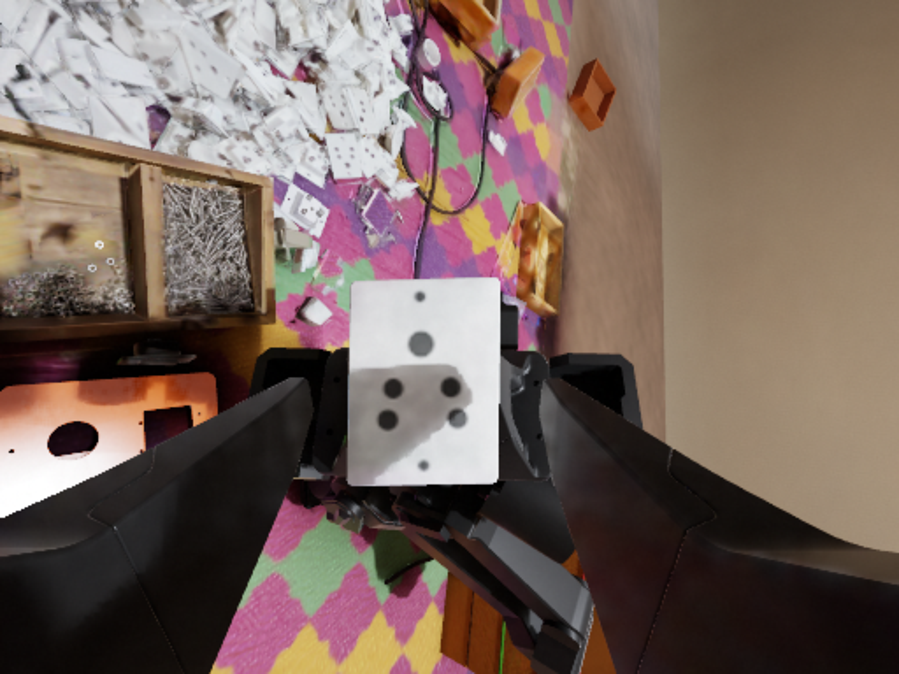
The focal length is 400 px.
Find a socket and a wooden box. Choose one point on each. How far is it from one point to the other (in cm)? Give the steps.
Socket: at (395, 409), depth ≈ 11.3 cm
Wooden box: at (543, 279), depth ≈ 98.4 cm
Gap across the image ≈ 29.3 cm
Depth gap = 98.4 - 11.3 = 87.1 cm
Total distance = √(gap across the image² + depth gap²) = √(29.3² + 87.1²) = 91.9 cm
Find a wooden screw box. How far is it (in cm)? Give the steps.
Pixel: (107, 181)
Opposite edges: (137, 146), (137, 333)
Span in the image = 333 - 146 = 187 px
Real span ≈ 15.0 cm
Distance = focal length × real span / span in the image = 400 × 15.0 / 187 = 32.1 cm
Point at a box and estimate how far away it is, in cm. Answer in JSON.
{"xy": [453, 618], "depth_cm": 63.6}
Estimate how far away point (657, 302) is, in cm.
183.7
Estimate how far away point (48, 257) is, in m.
0.32
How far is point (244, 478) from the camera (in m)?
0.07
